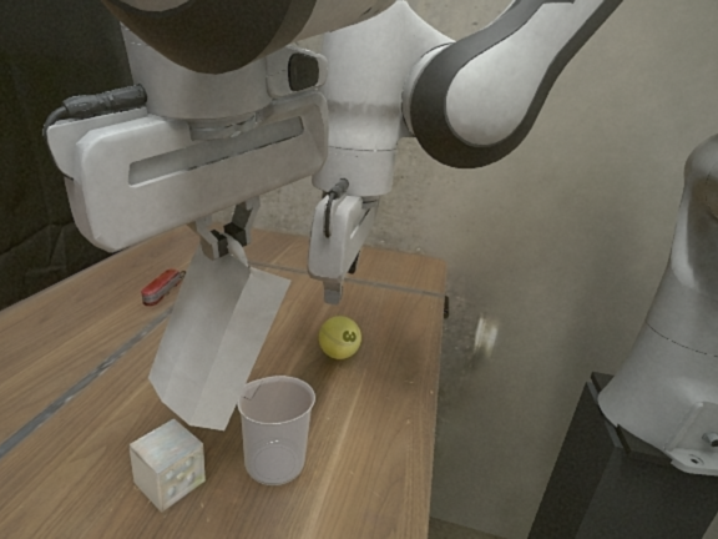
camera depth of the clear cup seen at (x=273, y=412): 51.2 centimetres
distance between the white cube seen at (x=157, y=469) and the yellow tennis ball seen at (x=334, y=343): 30.9 centimetres
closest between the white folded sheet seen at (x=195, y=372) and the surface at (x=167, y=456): the white folded sheet seen at (x=195, y=372)
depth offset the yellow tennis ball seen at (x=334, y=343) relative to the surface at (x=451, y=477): -71.9 centimetres
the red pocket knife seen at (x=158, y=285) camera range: 80.5 centimetres
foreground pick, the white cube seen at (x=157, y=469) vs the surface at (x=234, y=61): the surface at (x=234, y=61)
